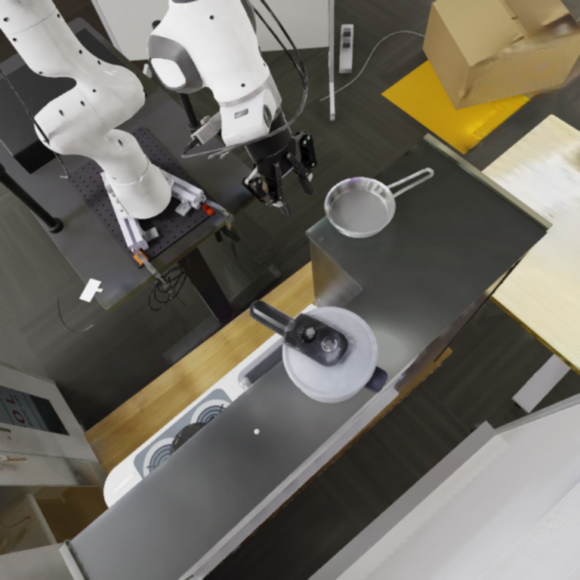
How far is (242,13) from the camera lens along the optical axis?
55.2 centimetres

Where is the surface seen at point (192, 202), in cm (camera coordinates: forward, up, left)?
(129.1, 25.5, 28.4)

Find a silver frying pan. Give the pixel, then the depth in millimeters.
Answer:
(347,198), 807 millimeters

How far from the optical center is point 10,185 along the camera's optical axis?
45.50 inches

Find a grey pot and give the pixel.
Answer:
[377,377]

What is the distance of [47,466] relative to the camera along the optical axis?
1453 millimetres

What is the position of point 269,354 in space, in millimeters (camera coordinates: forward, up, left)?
(1083, -159, 51)

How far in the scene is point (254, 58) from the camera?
58.4 centimetres

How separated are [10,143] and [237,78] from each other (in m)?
1.175

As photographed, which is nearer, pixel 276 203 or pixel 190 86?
pixel 190 86

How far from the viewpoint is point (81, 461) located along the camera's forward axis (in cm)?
169.0

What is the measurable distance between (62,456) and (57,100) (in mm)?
1231

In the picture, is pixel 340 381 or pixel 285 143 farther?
pixel 285 143

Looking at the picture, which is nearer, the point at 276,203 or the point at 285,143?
the point at 285,143

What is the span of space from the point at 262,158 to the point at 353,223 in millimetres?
202

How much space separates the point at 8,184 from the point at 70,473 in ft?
3.288

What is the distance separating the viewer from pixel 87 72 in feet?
2.985

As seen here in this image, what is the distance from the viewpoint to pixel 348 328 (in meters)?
0.612

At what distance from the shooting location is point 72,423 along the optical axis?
1.864 meters
